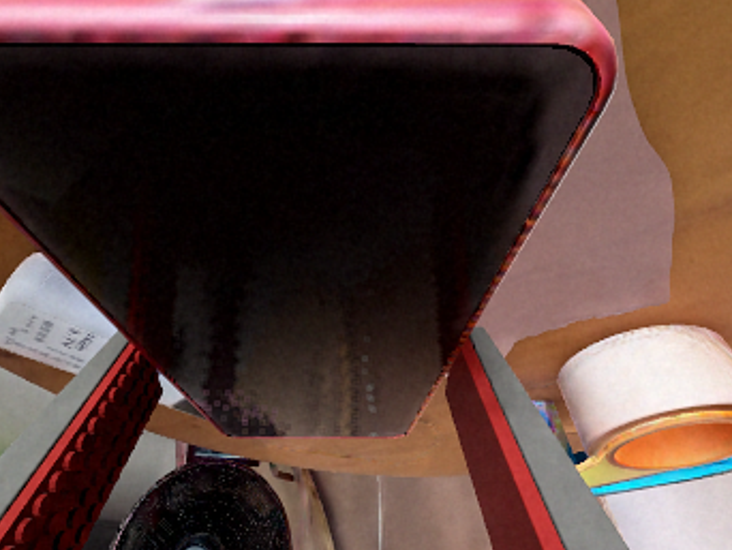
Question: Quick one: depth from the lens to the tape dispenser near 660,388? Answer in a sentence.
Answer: Along the camera's viewing axis, the tape dispenser near 660,388 is 22.3 cm out.

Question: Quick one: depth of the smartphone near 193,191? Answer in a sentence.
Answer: Along the camera's viewing axis, the smartphone near 193,191 is 5.1 cm out.

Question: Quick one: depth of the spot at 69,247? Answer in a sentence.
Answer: Along the camera's viewing axis, the spot at 69,247 is 5.9 cm out.

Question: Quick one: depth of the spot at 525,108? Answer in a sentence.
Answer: Along the camera's viewing axis, the spot at 525,108 is 4.3 cm out.

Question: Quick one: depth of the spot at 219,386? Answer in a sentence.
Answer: Along the camera's viewing axis, the spot at 219,386 is 11.5 cm out.

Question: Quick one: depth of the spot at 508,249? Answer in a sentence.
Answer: Along the camera's viewing axis, the spot at 508,249 is 6.5 cm out.

